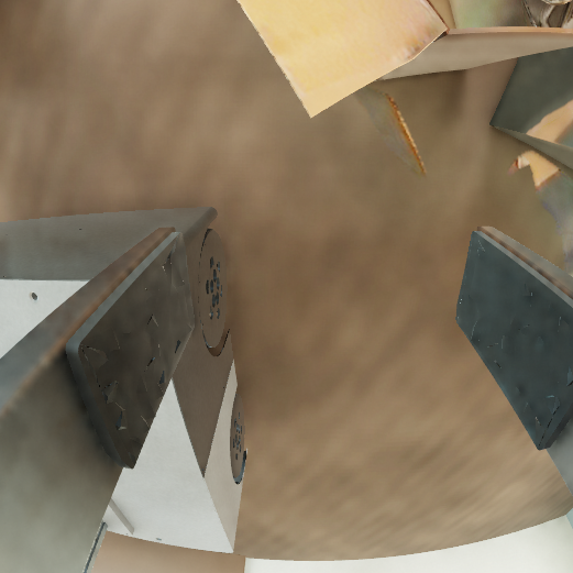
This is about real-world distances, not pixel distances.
[request] What's the as-the-crow-flies distance from point (129, 108) to point (128, 494)? Round it.
[reply] 0.64 meters
[request] What's the as-the-crow-flies distance from point (9, 175) to point (448, 444)? Round it.
[reply] 1.28 meters
[request] What's the as-the-crow-flies distance from point (28, 54) to point (405, 520)? Round it.
[reply] 1.74 meters
